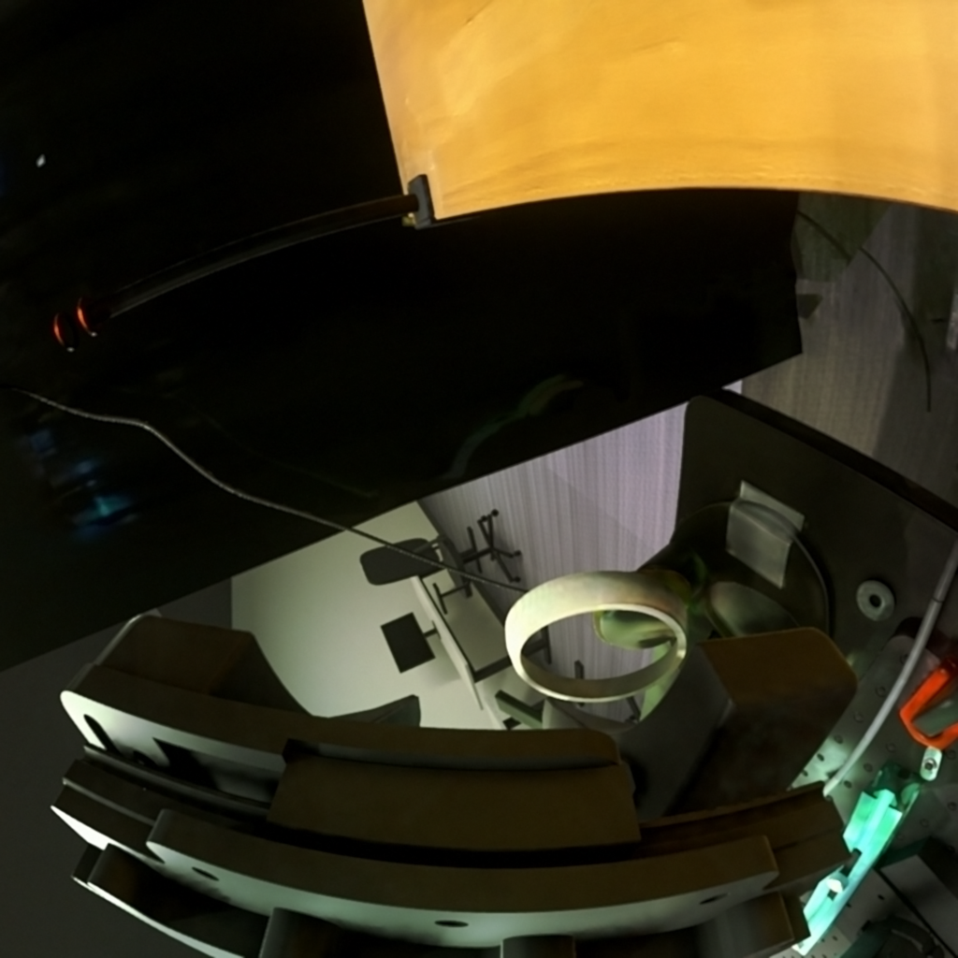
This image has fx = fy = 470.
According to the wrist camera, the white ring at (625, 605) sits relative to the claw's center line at 0.7 cm up.
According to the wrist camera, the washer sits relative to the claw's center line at 3.0 cm up.
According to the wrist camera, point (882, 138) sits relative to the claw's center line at 19.2 cm up.
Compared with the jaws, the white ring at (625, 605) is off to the right.
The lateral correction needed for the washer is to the right.
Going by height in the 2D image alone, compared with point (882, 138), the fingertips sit lower.
